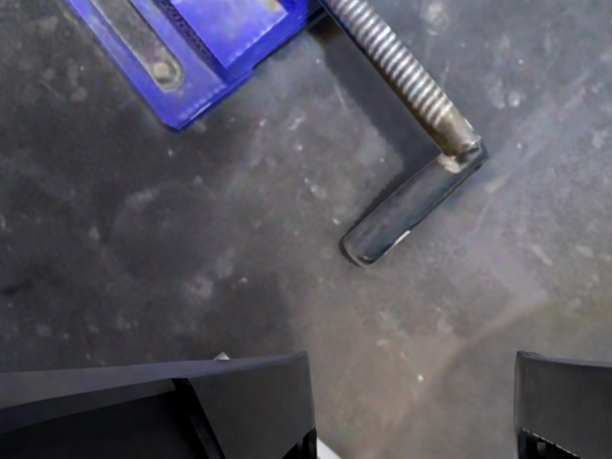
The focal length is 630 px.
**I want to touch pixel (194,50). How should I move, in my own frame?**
0.073 metres to the left, 0.061 metres up, 0.168 metres forward.

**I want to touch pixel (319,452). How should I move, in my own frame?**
0.021 metres to the left, 0.082 metres down, 0.126 metres forward.

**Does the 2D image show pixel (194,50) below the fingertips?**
No.

